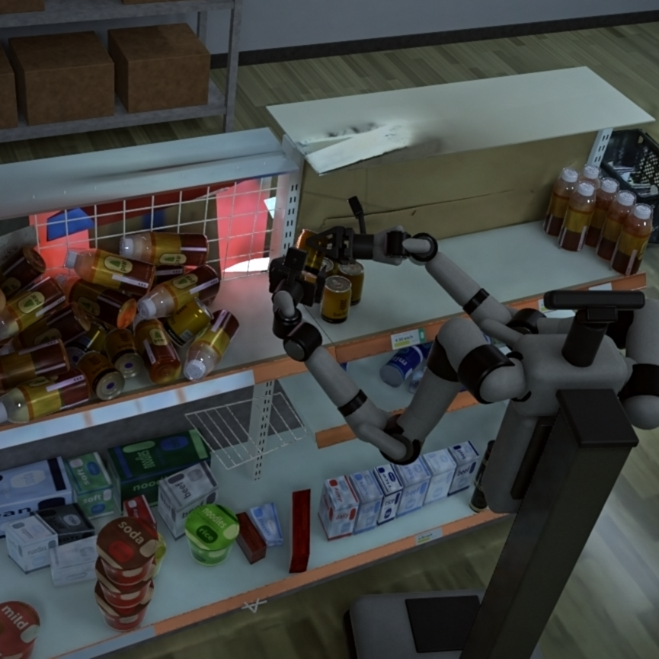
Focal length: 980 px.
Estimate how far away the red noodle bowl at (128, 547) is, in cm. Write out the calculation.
Physical size ≈ 15.7 cm
Opposite edges: (127, 516), (127, 585)
Size in the image = 585 - 516 = 69 px
Depth = focal length · physical size / size in the image = 980 · 15.7 / 69 = 223.0 cm
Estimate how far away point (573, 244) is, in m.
2.58
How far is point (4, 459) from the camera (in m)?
2.56
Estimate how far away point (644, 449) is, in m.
3.35
